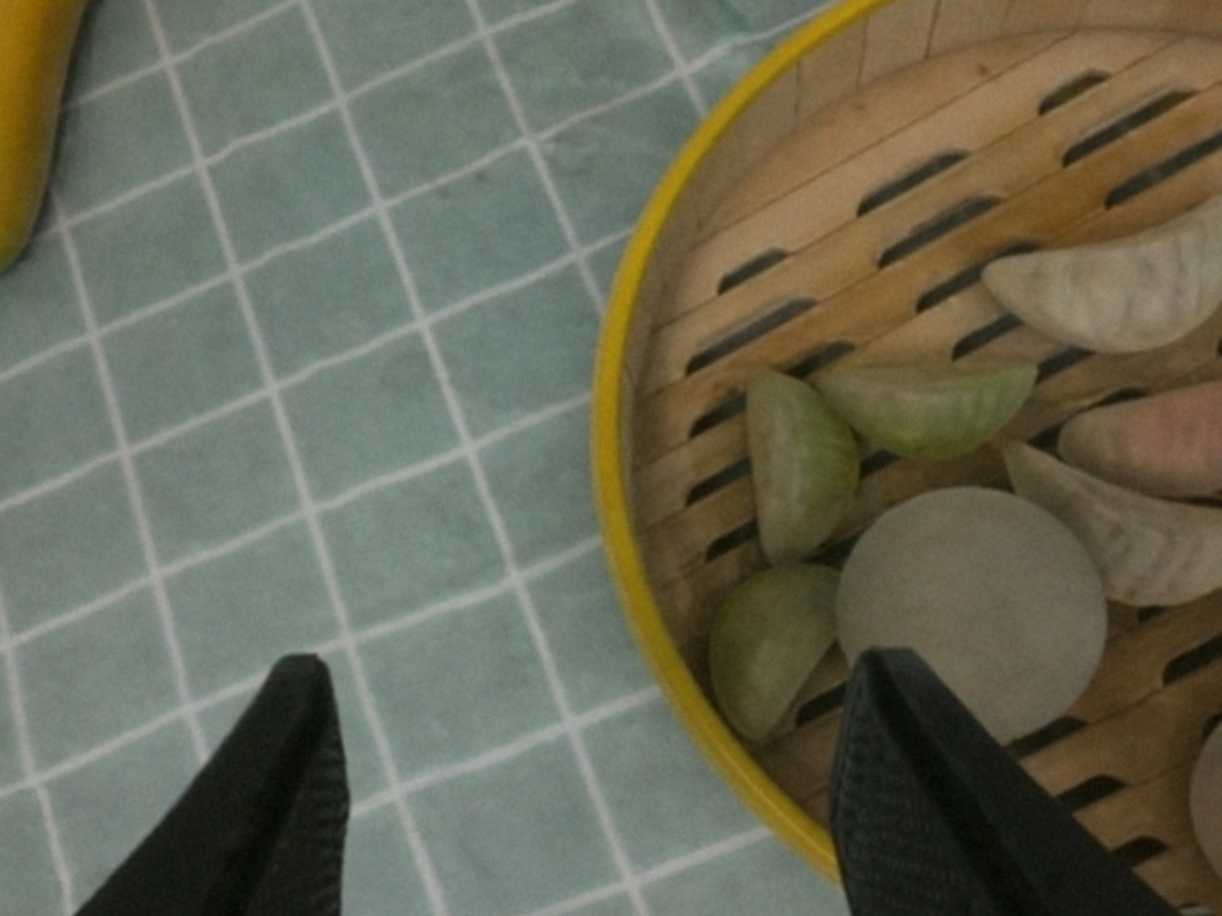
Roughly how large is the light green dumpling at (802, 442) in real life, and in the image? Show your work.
Physical size ≈ 3.8 cm
Edge pixels: (795, 379), (814, 547)
Size in pixels = √((814 - 795)² + (547 - 379)²) = 169 px
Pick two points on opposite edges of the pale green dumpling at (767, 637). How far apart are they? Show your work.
Physical size ≈ 3.7 cm
Edge pixels: (721, 706), (817, 565)
Size in pixels = √((817 - 721)² + (706 - 565)²) = 171 px
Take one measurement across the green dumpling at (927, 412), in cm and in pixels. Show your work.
Physical size ≈ 2.0 cm
Edge pixels: (926, 366), (930, 460)
Size in pixels = √((930 - 926)² + (460 - 366)²) = 94 px
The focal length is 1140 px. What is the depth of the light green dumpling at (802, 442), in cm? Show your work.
Depth = focal length · physical size / size in pixels = 1140 · 3.8 / 169 = 25.6 cm
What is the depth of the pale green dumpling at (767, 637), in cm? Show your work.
Depth = focal length · physical size / size in pixels = 1140 · 3.7 / 171 = 24.7 cm
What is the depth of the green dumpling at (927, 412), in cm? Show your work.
Depth = focal length · physical size / size in pixels = 1140 · 2.0 / 94 = 24.3 cm
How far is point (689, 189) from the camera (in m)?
0.257
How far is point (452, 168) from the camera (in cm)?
33.1
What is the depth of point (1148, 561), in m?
0.225
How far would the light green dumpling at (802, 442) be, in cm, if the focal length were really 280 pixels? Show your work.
Depth = focal length · physical size / size in pixels = 280 · 3.8 / 169 = 6.3 cm
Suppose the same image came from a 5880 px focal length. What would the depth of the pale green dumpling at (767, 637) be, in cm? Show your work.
Depth = focal length · physical size / size in pixels = 5880 · 3.7 / 171 = 127.2 cm
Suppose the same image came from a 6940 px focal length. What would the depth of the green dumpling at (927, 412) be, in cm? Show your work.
Depth = focal length · physical size / size in pixels = 6940 · 2.0 / 94 = 147.7 cm
